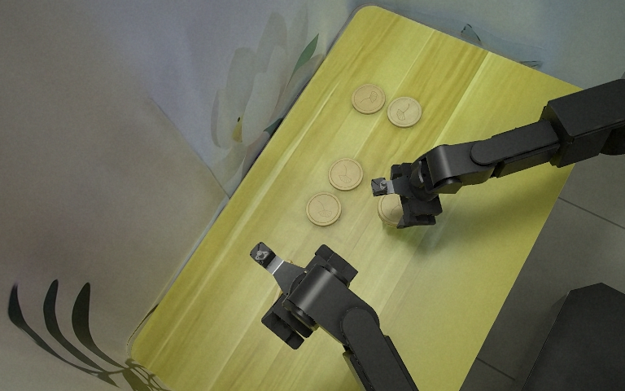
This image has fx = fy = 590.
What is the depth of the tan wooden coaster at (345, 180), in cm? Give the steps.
Physical span ~ 7.7 cm
Edge pixels: (328, 174), (363, 174)
Span in the image = 363 - 328 = 35 px
Depth = focal length * physical span / span in the image = 590 * 7.7 / 35 = 129.8 cm
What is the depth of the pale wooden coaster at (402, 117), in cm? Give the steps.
Physical span ~ 7.6 cm
Edge pixels: (387, 115), (421, 108)
Span in the image = sqrt((421 - 387)**2 + (115 - 108)**2) = 35 px
Depth = focal length * physical span / span in the image = 590 * 7.6 / 35 = 128.1 cm
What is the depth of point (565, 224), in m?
1.928
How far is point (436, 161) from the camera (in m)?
1.009
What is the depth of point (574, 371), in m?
1.542
